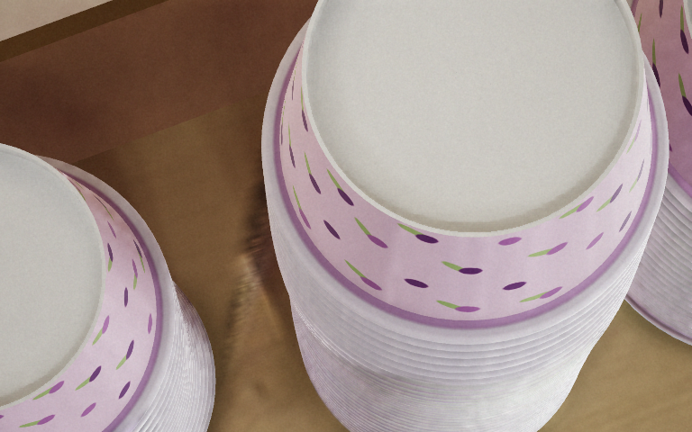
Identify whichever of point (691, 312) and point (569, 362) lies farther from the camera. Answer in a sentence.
It would be point (691, 312).

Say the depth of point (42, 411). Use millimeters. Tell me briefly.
Approximately 646 mm.

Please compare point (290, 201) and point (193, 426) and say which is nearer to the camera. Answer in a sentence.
Point (290, 201) is in front.

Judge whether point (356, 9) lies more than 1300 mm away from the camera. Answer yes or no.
no

